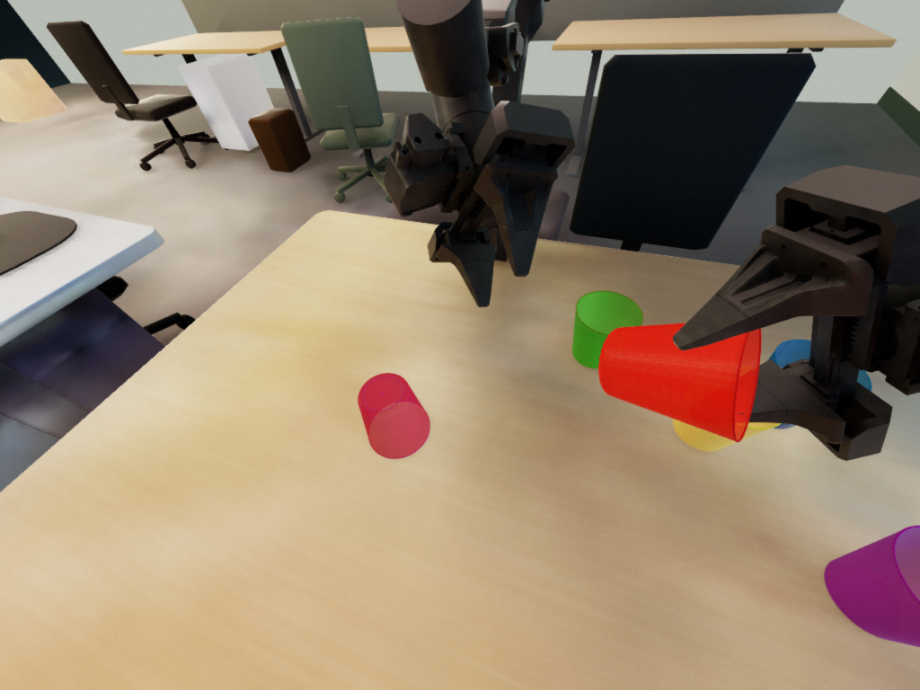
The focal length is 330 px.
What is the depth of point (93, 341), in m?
0.87
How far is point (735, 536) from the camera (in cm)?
31.2
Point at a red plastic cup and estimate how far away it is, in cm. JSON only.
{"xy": [710, 391], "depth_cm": 18.6}
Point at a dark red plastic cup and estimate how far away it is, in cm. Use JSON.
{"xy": [390, 429], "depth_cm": 34.0}
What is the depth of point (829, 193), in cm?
15.2
